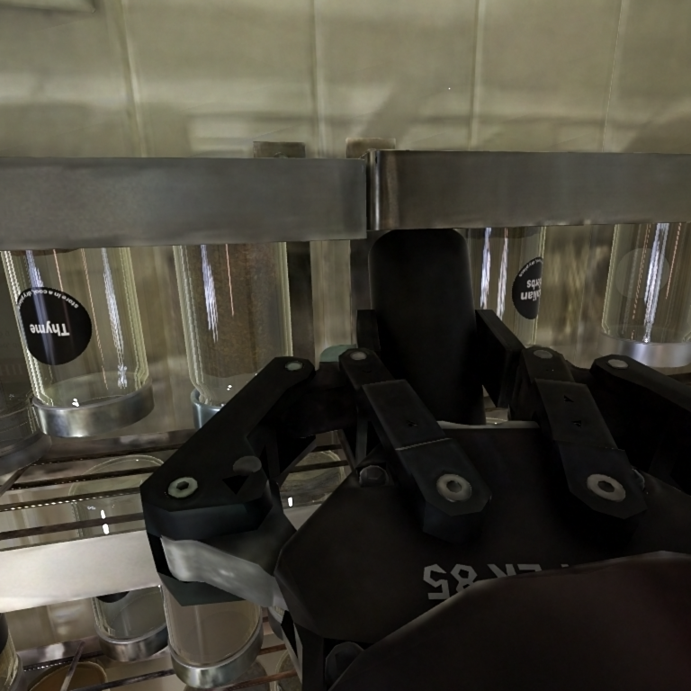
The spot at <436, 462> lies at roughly 0.076 m from the camera.
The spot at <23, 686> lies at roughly 0.192 m from the camera.
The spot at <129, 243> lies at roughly 0.128 m from the camera.
